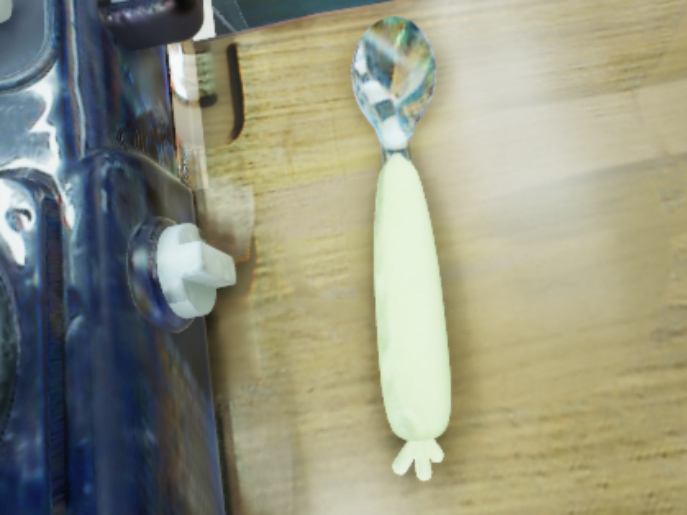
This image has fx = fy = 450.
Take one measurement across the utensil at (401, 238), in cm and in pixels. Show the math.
True size: about 14.9 cm
Endpoints: (391, 16), (412, 460)
Apparent size = sqrt((412 - 391)^2 + (460 - 16)^2) = 444 px
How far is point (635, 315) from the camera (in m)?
0.153
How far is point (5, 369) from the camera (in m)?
0.102
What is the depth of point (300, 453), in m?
0.144
